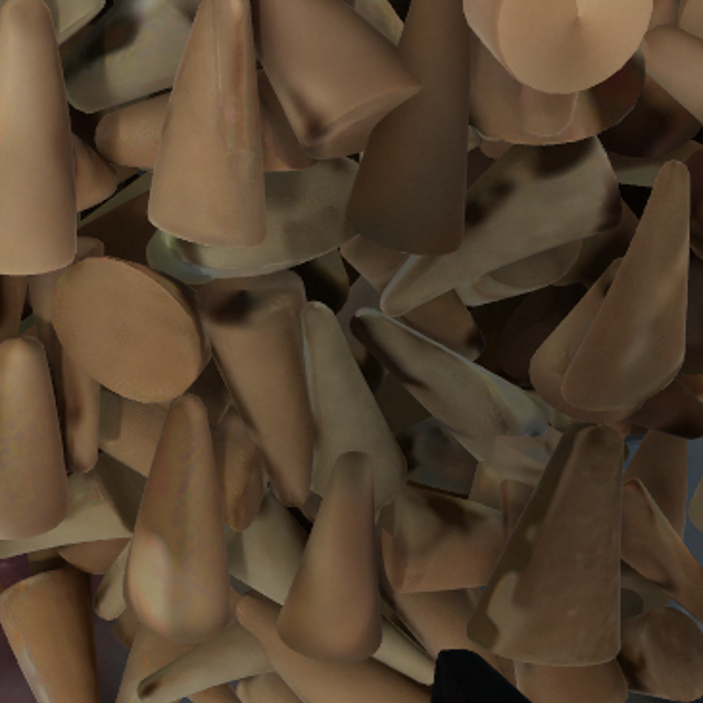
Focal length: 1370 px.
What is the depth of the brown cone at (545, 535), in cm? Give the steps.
Physical span ≈ 3.1 cm
Edges: (542, 664), (547, 465)
Apparent span = √((547 − 542)² + (664 − 465)²) = 199 px
Distance from the camera = focal length × physical span / apparent span = 1370 × 3.1 / 199 = 21.3 cm
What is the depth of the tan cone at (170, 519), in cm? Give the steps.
Physical span ≈ 3.7 cm
Edges: (163, 427), (181, 643)
Apparent span = √((181 − 163)² + (643 − 427)²) = 217 px
Distance from the camera = focal length × physical span / apparent span = 1370 × 3.7 / 217 = 23.4 cm
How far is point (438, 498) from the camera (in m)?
0.24
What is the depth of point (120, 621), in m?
0.27
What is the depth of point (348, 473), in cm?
22.7
